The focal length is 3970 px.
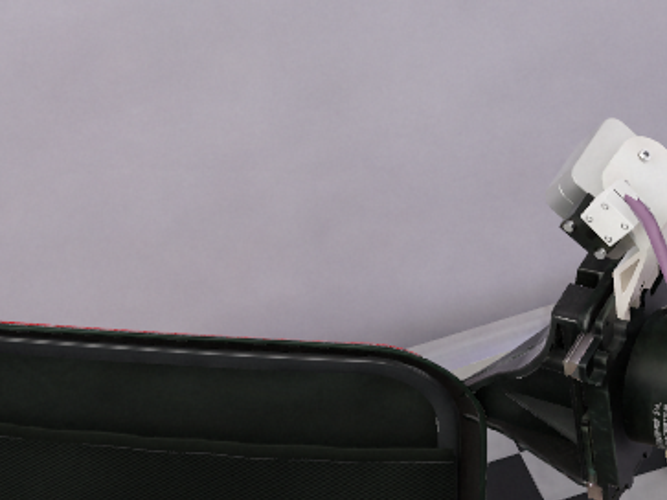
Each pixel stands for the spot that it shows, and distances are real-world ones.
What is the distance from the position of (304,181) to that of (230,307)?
0.303 feet

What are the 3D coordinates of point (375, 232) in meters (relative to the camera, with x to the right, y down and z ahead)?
(0.022, -0.009, 2.044)

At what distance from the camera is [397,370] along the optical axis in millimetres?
1716

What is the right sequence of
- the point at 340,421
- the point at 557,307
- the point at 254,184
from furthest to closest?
the point at 254,184 > the point at 340,421 > the point at 557,307

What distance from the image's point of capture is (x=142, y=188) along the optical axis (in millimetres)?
1951

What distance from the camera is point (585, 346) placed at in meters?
1.622

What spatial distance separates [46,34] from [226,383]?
212mm

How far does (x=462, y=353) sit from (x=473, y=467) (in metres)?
0.375

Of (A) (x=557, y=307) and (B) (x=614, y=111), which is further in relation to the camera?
(B) (x=614, y=111)

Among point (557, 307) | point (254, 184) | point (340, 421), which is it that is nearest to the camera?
point (557, 307)

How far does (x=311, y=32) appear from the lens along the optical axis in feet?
6.274

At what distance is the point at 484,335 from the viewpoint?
2133 mm

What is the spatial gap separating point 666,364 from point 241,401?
0.679 ft

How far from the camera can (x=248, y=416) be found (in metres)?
1.745

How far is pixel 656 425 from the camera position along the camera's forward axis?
164.1cm

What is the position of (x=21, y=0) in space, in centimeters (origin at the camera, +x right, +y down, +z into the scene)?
(-14.3, -11.4, 182.2)

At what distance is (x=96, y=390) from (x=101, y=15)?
20.0 cm

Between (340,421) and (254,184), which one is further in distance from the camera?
(254,184)

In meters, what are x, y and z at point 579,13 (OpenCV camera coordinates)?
(0.123, -0.118, 1.977)

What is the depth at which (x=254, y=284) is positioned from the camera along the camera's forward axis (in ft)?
6.689

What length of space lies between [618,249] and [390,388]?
15.8 centimetres

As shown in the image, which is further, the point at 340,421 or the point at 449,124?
the point at 449,124

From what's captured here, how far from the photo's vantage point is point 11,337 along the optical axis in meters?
1.726
